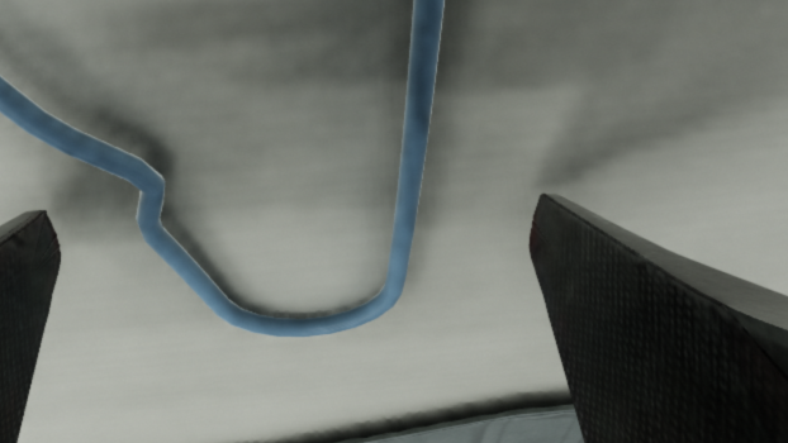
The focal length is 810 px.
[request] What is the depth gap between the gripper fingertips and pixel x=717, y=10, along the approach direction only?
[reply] 0.010 m
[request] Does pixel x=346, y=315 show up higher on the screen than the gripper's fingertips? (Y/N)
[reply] N
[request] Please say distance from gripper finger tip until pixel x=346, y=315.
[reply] 0.056 m
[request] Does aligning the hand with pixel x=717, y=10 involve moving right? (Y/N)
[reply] Y
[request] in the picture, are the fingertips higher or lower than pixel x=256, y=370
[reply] higher
